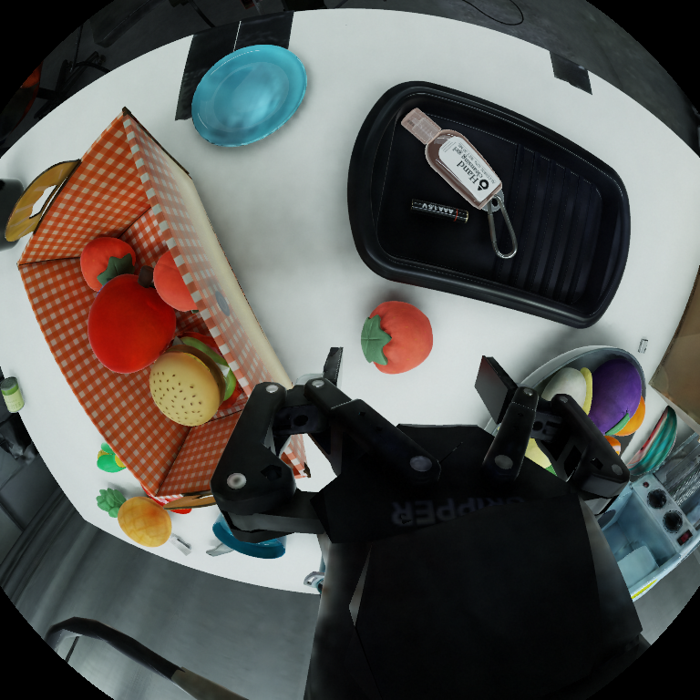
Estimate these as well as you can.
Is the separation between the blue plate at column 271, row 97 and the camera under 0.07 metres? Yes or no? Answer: no
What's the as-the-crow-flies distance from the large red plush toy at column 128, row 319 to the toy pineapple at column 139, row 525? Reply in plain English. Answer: The straight-line distance between the large red plush toy at column 128, row 319 and the toy pineapple at column 139, row 525 is 0.373 metres.
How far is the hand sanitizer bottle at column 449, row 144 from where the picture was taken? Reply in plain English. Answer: Relative to the camera, the hand sanitizer bottle at column 449, row 144 sits at a depth of 0.160 metres.
